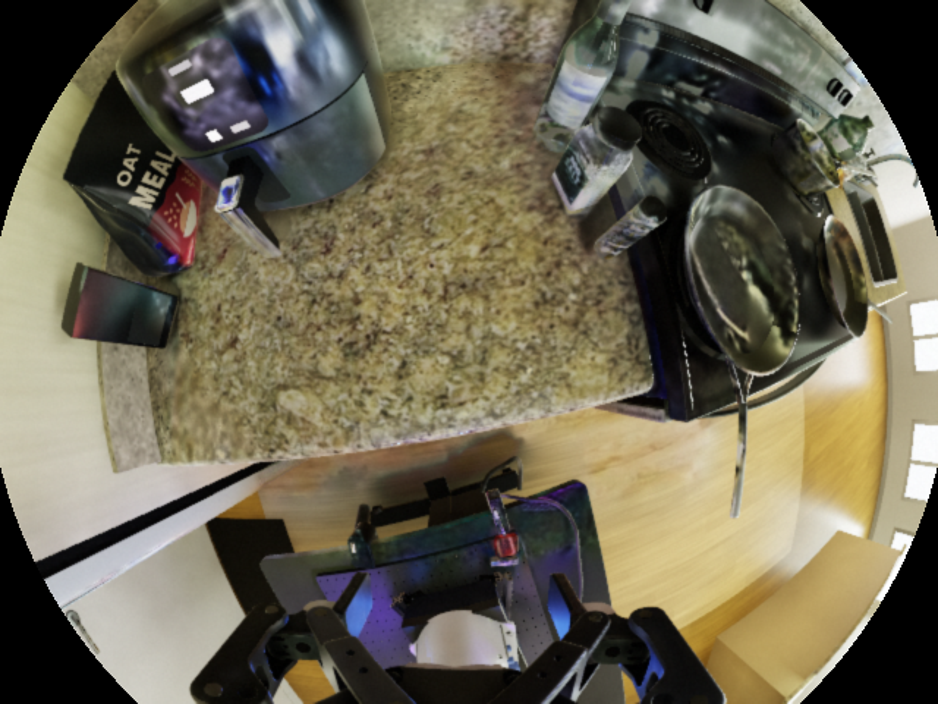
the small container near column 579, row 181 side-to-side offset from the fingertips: Right: 14.4 centimetres
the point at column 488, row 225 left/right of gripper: Right
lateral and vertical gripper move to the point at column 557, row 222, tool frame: Right: 12.8 centimetres; up: 33.5 centimetres
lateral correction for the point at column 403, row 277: Left: 7.8 centimetres
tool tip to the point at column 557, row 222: 43.1 centimetres
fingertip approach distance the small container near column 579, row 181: 17.4 centimetres
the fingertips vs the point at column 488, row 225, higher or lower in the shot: Lower
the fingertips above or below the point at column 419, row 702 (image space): Above
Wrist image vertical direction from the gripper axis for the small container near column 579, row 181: Up
